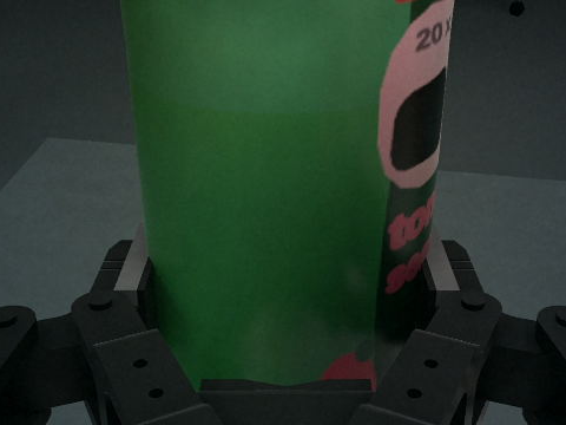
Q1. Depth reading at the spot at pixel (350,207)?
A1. 0.156 meters.

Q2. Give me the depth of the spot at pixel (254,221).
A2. 0.155 meters.

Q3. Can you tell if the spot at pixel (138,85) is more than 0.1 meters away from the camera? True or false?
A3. True.

